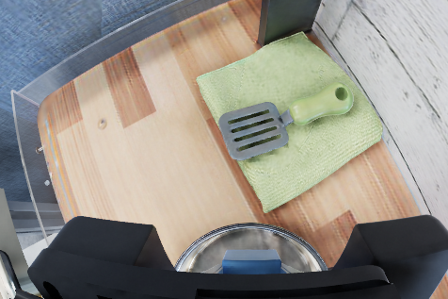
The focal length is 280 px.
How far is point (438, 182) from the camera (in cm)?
14.6
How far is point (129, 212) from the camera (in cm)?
18.0
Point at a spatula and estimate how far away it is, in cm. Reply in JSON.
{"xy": [315, 109], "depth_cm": 17.6}
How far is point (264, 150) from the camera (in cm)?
17.8
